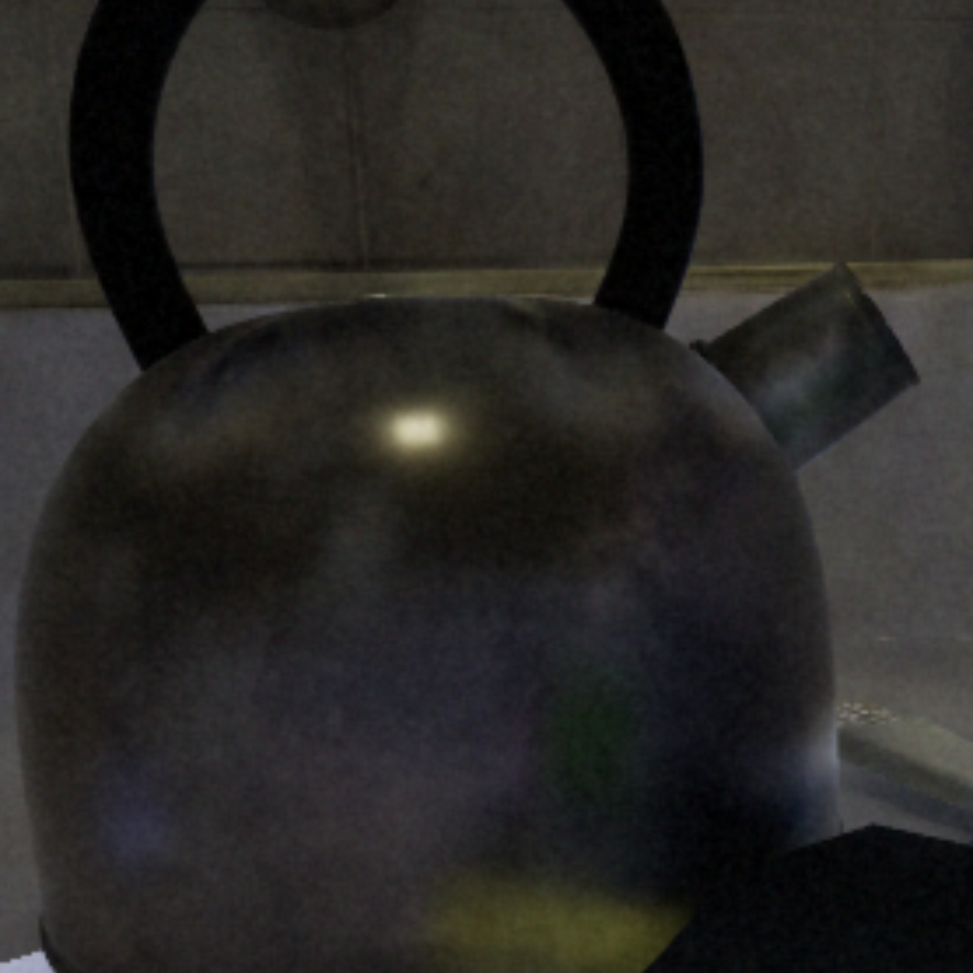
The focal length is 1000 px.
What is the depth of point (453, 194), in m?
0.404
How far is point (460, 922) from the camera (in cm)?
16.2
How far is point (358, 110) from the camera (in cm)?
39.4
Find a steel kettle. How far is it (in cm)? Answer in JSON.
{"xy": [453, 575], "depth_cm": 15.8}
